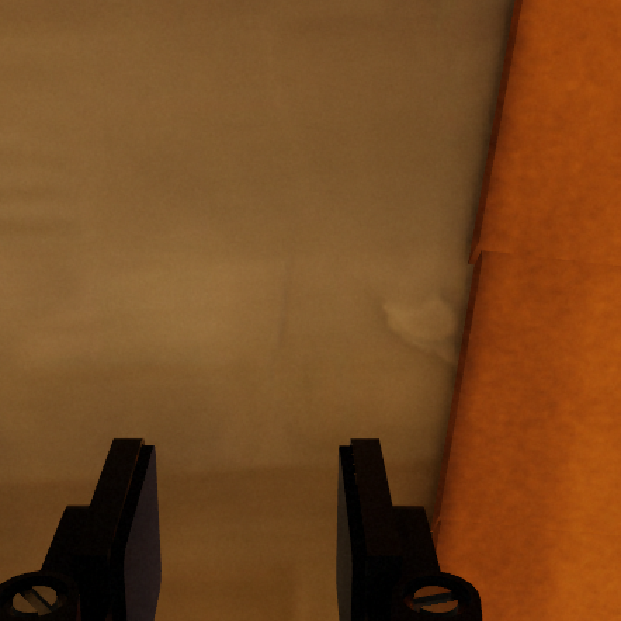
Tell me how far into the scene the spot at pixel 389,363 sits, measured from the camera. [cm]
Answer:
Around 24.7 centimeters
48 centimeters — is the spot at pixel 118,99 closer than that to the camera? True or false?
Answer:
True
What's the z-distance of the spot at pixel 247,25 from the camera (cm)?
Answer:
Around 22.4 centimeters
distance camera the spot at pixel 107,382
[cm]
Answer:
Around 24.6 centimeters
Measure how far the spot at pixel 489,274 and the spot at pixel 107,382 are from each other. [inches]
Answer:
Around 3.8 inches
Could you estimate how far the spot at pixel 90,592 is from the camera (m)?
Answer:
Around 0.141 meters
